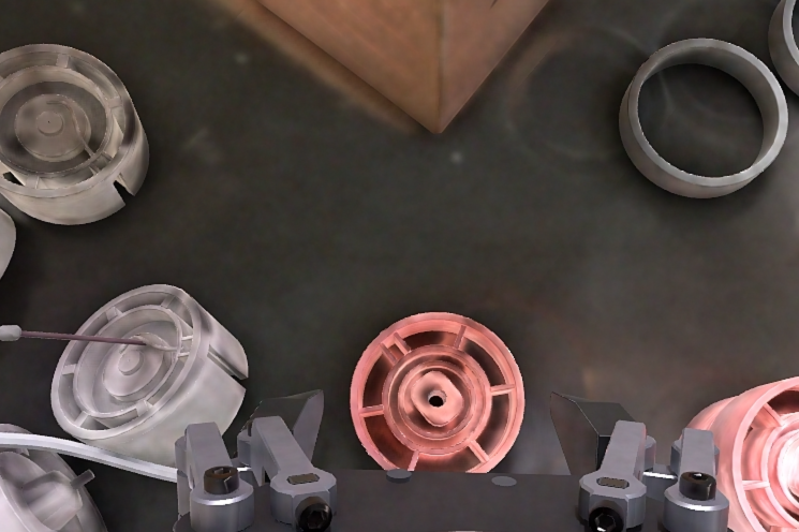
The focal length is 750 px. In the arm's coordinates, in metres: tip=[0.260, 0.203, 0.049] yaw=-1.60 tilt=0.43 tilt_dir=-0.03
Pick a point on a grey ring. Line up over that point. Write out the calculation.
Grey ring: at (652, 170)
Where the gripper would land: (434, 405)
Gap right in the picture ≈ 0.076 m
Gap up in the picture ≈ 0.083 m
Picture right, in the arm's axes = (cos(yaw), sin(yaw)) = (cos(-1.60), sin(-1.60)) = (-0.029, -1.000)
Picture up, in the arm's axes = (-sin(yaw), cos(yaw)) = (1.000, -0.029)
Move = gap right × picture right + gap up × picture up = 0.076 × (-0.029, -1.000) + 0.083 × (1.000, -0.029) = (0.081, -0.078) m
Goal = tip + move = (0.260, 0.203) + (0.081, -0.078) = (0.341, 0.125) m
Distance to move = √(0.081² + (-0.078)²) = 0.112 m
Already lined up (within 0.02 m)? 0.112 ≥ 0.02, so no
